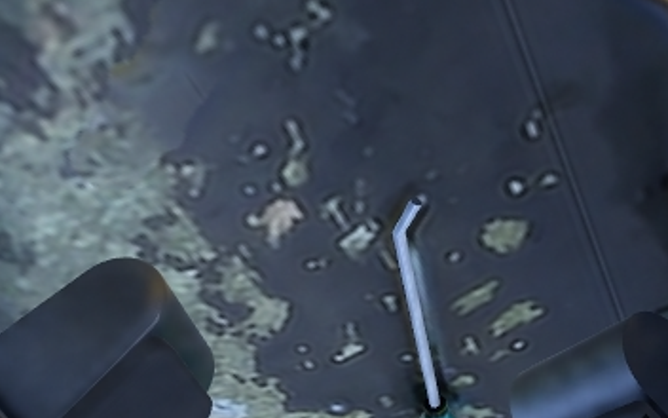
est. distance the surface at (120, 278) to the surface at (619, 289) (inches) ... 6.4
relative depth the surface at (429, 392) wrt the surface at (564, 204) (inches) ... 1.6
straight-line distance the surface at (564, 204) to the surface at (439, 401) (inches) ... 3.1
the surface at (619, 289) depth (inches) ... 9.2
camera-to-surface at (120, 278) distance (inches) ... 4.2
depth at the surface at (439, 401) (inches) ... 10.2
range to the surface at (226, 409) (inches) ... 10.9
